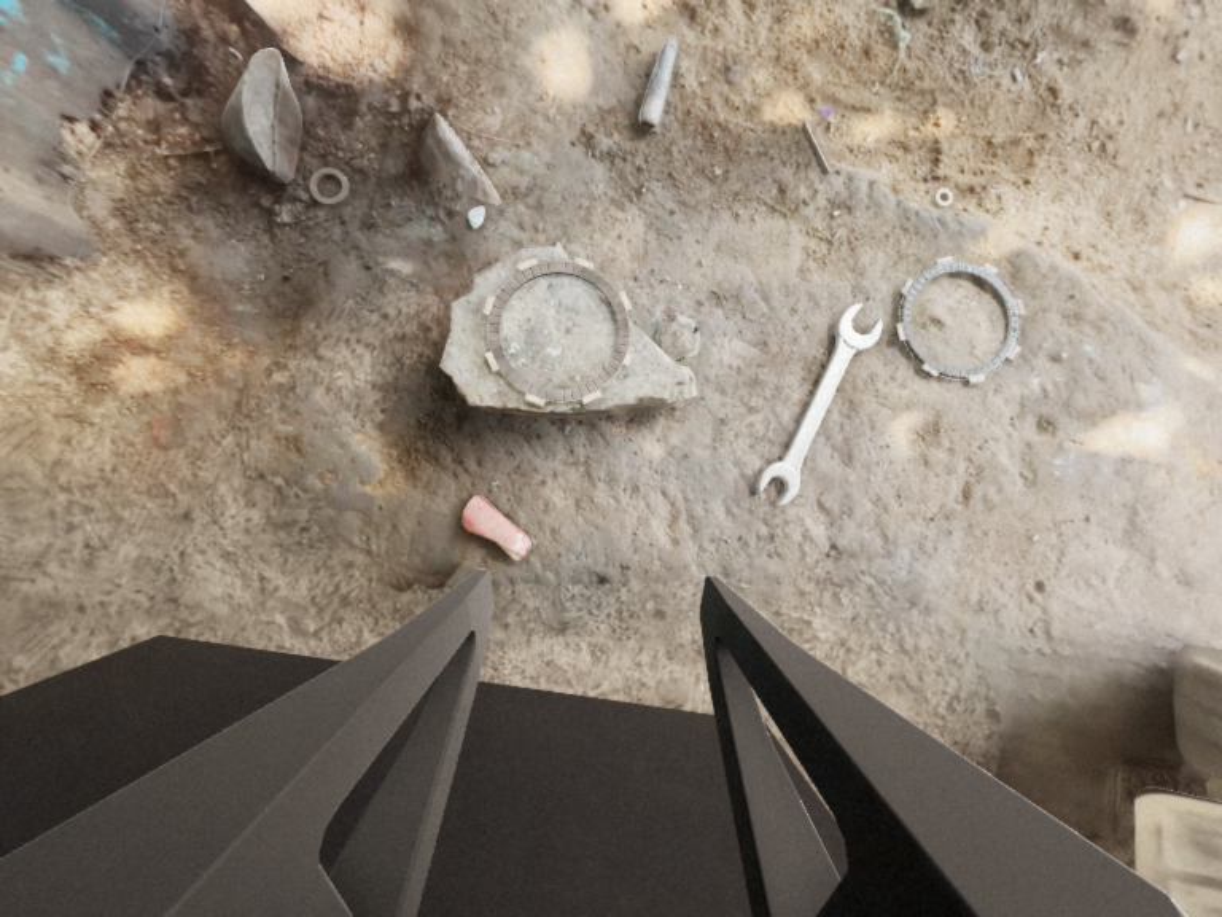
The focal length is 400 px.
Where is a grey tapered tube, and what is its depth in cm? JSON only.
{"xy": [664, 74], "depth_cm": 36.4}
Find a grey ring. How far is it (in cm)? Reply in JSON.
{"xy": [984, 274], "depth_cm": 38.4}
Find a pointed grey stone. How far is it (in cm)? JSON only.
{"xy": [433, 144], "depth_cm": 35.3}
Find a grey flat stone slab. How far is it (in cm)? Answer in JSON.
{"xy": [657, 376], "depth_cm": 33.2}
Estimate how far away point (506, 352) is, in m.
0.321
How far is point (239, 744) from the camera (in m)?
0.046
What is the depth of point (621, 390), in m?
0.326
